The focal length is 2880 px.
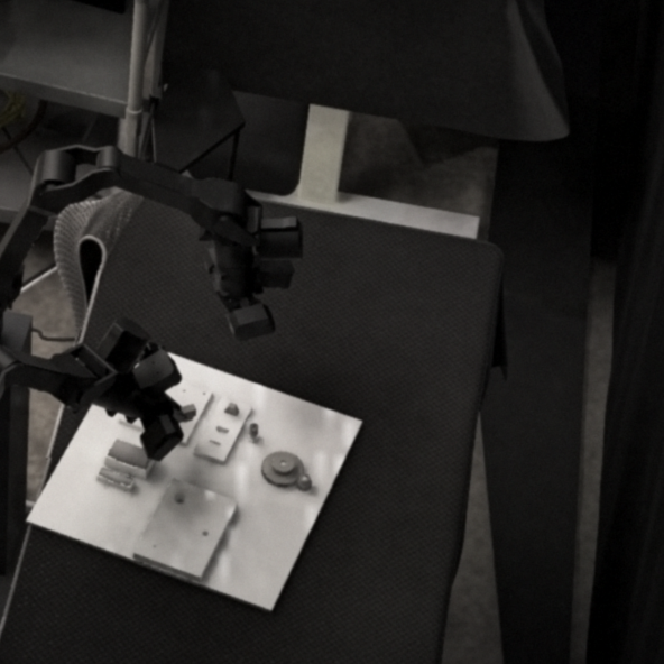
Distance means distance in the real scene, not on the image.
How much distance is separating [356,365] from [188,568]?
1.600ft

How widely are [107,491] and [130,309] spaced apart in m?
0.366

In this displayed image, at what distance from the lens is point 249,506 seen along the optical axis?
4.234m

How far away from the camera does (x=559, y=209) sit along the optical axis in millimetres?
5804

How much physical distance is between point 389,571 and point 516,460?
1.212 meters

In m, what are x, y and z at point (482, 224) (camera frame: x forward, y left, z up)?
(5.771, -0.302, 0.215)

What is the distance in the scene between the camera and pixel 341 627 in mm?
4118

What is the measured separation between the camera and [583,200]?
19.120ft

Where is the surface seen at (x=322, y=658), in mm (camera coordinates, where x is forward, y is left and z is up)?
(4078, 14, -463)

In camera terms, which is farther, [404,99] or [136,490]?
[404,99]

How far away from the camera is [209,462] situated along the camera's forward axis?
14.042 ft

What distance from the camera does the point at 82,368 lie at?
4049mm

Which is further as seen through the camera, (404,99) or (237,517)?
(404,99)

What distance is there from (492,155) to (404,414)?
5.272 feet

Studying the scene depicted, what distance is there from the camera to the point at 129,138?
17.220 ft

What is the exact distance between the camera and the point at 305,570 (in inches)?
164.49

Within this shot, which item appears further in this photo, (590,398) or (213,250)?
(590,398)
